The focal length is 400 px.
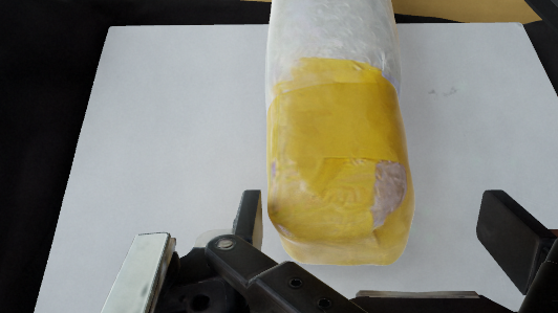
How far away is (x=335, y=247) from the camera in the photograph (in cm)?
16.2

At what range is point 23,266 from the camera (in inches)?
7.99

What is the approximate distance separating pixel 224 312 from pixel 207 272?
0.54 inches

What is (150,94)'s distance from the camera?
255 millimetres

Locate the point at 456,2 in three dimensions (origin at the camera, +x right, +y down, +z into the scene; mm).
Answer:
(150, -130, 334)

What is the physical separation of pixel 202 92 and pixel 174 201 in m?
0.076

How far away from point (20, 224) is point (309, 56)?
0.174 meters

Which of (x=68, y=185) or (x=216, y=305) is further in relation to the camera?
(x=68, y=185)

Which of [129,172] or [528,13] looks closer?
[129,172]

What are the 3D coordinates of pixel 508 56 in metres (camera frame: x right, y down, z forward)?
(0.159, -0.070, 0.273)

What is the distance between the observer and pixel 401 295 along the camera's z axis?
0.096 m

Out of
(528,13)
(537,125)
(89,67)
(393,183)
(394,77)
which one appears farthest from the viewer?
(528,13)

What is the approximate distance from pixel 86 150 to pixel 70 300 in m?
0.085

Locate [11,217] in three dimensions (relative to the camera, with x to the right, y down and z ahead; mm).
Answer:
(-141, 32, 213)

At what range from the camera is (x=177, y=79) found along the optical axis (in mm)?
262

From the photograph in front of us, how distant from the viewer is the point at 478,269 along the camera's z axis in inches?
7.76

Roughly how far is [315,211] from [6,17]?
22.0 centimetres

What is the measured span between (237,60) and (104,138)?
98 millimetres

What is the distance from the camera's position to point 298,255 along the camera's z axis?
0.597ft

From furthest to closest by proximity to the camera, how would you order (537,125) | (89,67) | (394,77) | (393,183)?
(89,67) > (537,125) > (394,77) > (393,183)

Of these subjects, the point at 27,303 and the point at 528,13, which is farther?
the point at 528,13

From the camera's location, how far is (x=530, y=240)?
12.2cm

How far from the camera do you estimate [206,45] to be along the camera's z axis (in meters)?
0.278
